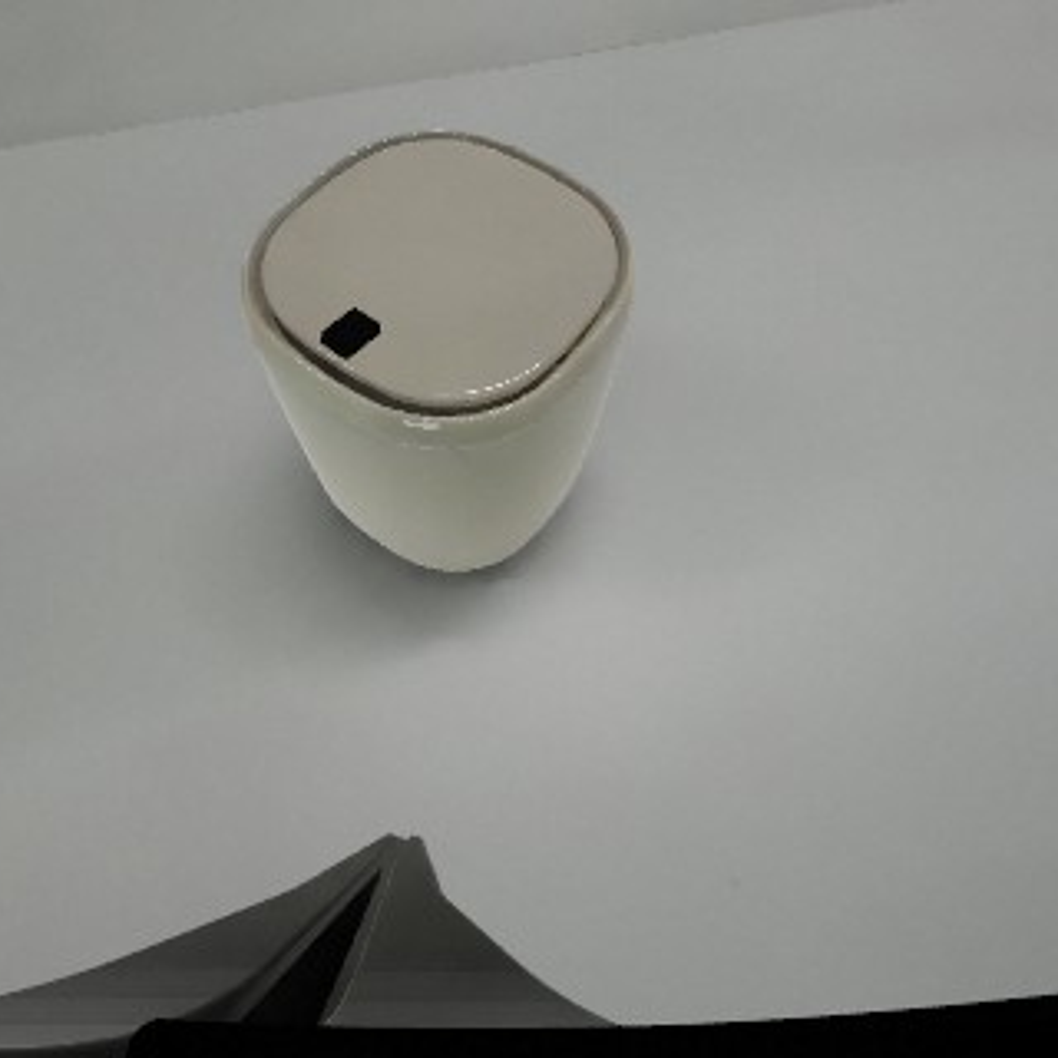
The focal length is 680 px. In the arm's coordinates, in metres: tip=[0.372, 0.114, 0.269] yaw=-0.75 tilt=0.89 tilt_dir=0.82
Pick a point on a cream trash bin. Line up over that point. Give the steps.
Cream trash bin: at (438, 355)
Where the gripper would land: (449, 852)
Offset right in the picture ≈ -0.002 m
Offset up in the picture ≈ 0.146 m
Picture right, in the arm's axes = (cos(yaw), sin(yaw)) = (cos(-0.75), sin(-0.75)) = (0.732, -0.682)
Picture up, in the arm's axes = (-sin(yaw), cos(yaw)) = (0.682, 0.732)
Move = offset right × picture right + offset up × picture up = -0.002 × (0.732, -0.682) + 0.146 × (0.682, 0.732) = (0.098, 0.108) m
Target = tip + move = (0.372, 0.114) + (0.098, 0.108) = (0.470, 0.222) m
Distance to move = √(0.098² + 0.108²) = 0.146 m
Lined up to begin with (within 0.02 m)? 0.146 ≥ 0.02, so no
